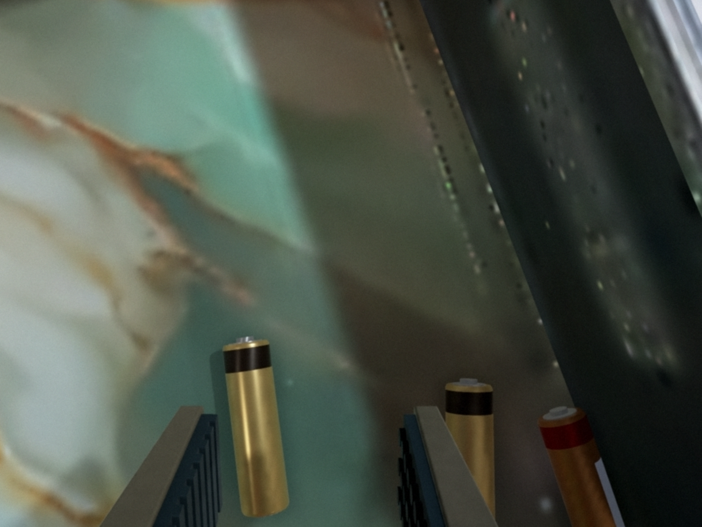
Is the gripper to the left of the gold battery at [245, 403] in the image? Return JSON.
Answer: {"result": false}
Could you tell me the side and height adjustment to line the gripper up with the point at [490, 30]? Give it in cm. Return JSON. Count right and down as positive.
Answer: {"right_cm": 4.5, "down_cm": -8.3}
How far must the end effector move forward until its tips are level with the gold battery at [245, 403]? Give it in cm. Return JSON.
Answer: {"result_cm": 5.5}
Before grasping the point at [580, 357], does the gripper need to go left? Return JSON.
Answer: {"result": false}
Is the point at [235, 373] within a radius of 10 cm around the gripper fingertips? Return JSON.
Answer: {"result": true}
